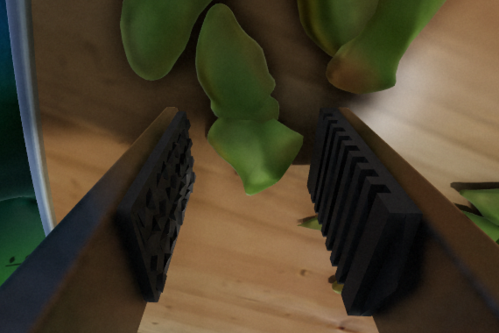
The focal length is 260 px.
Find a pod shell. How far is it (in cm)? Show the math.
Position in the image: (238, 147)
Opposite edges: (240, 119), (282, 175)
Size in the image = sqrt((282 - 240)^2 + (175 - 119)^2) = 70 px
Physical size: about 1.9 cm
Distance = focal length * physical size / size in the image = 260 * 1.9 / 70 = 7.1 cm
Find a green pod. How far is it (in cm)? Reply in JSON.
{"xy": [148, 33], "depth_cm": 5.8}
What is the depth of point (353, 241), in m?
0.044
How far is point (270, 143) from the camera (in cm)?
7.0
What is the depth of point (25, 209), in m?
0.297
